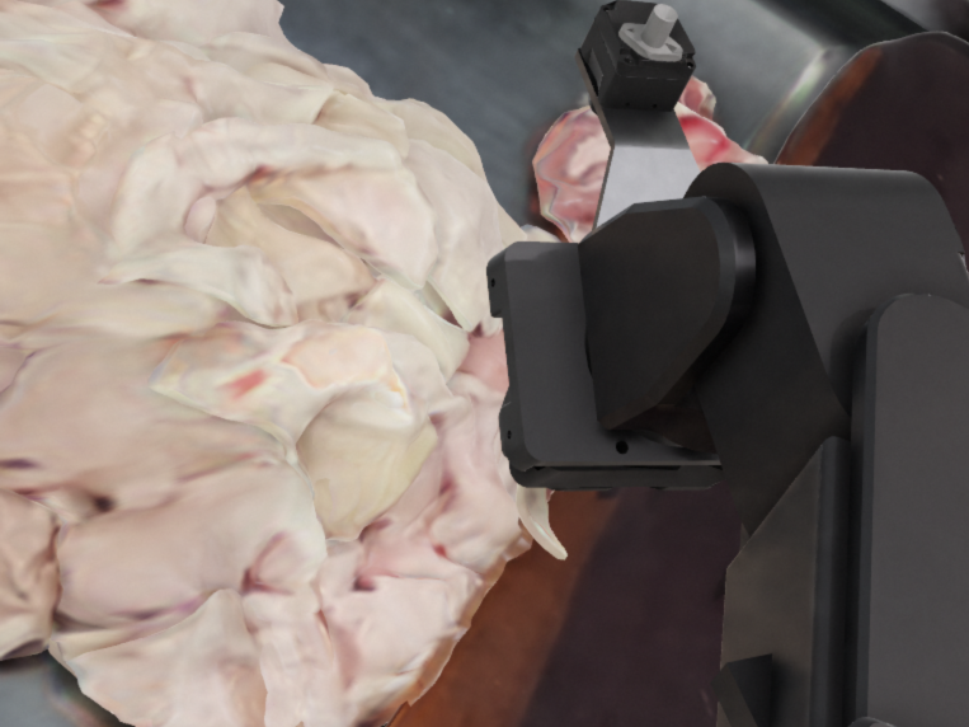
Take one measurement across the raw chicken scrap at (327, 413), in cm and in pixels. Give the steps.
Actual size ≈ 8.8 cm
Edges: (221, 321), (411, 485)
Size in pixels = √((411 − 221)² + (485 − 321)²) = 251 px
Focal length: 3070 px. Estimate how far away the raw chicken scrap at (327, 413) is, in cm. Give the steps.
Depth = focal length × actual size ÷ size in pixels = 3070 × 8.8 ÷ 251 = 107.6 cm
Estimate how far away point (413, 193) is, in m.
1.068
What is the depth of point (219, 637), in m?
1.047
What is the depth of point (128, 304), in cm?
103.4
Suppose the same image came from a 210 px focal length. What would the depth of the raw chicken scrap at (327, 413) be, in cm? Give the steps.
Depth = focal length × actual size ÷ size in pixels = 210 × 8.8 ÷ 251 = 7.4 cm
